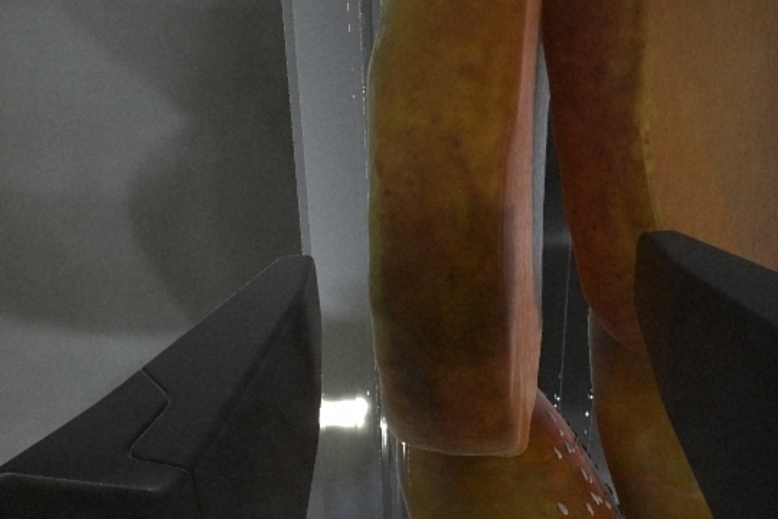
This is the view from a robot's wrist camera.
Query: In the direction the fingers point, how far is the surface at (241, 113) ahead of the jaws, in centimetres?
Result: 7.2 cm
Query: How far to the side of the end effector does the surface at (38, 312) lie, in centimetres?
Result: 7.8 cm to the left
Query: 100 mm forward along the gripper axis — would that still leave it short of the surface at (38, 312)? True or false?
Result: false
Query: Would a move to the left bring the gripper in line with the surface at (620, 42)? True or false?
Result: false
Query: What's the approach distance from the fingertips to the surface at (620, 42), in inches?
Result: 1.6 in
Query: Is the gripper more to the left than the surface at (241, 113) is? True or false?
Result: false
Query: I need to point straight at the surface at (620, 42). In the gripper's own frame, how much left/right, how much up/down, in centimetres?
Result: 2.5 cm to the right; 2.0 cm up
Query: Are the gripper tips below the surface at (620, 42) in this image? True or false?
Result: true
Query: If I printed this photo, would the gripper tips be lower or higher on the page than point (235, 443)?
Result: higher
